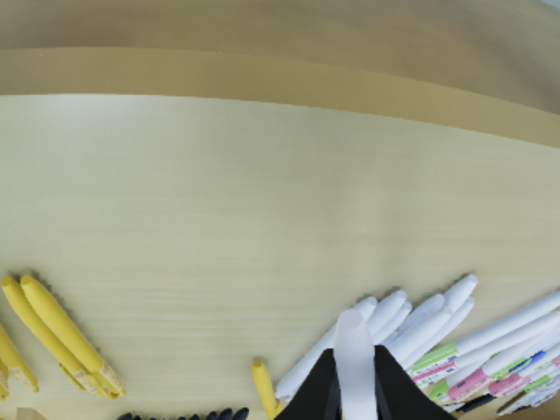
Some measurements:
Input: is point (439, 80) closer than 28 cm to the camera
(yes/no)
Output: No.
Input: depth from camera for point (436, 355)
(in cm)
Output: Depth: 27.4 cm.
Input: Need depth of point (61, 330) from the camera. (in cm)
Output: Looks like 18.0 cm.
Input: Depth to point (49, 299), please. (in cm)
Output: Depth: 16.7 cm.
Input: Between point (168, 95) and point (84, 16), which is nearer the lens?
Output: Looks like point (168, 95).
